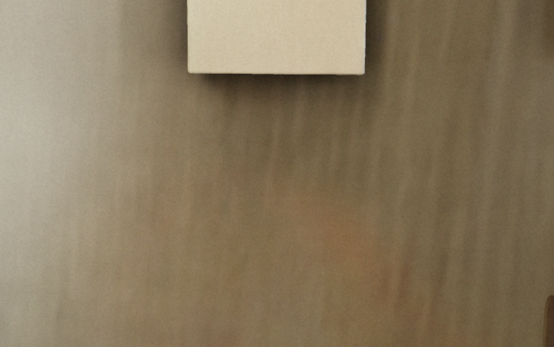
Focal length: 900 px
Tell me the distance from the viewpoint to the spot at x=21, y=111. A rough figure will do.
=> Around 6 inches
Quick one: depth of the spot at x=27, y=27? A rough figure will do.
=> Around 6 inches
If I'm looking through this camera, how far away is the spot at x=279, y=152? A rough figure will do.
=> Around 6 inches
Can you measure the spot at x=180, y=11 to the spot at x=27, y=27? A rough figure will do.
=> Around 1 inch
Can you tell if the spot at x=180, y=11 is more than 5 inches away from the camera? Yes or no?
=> Yes
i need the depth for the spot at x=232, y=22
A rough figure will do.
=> Around 6 inches
